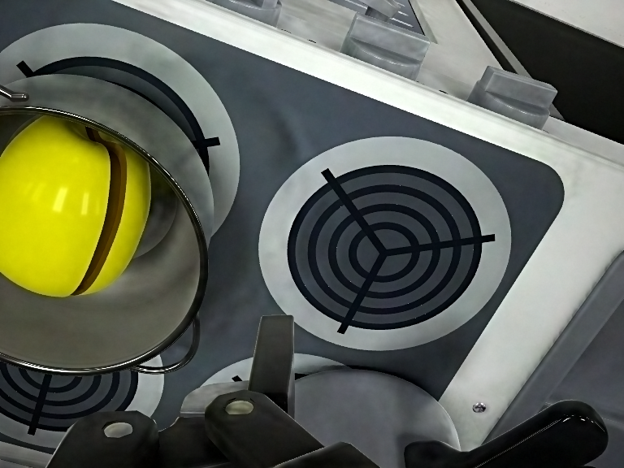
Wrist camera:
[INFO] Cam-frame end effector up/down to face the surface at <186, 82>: Up
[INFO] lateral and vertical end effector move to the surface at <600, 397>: Right 14 cm; down 16 cm
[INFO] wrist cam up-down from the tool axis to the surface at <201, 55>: Up 6 cm
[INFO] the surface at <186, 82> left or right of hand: Left
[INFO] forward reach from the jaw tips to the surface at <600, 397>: 26 cm
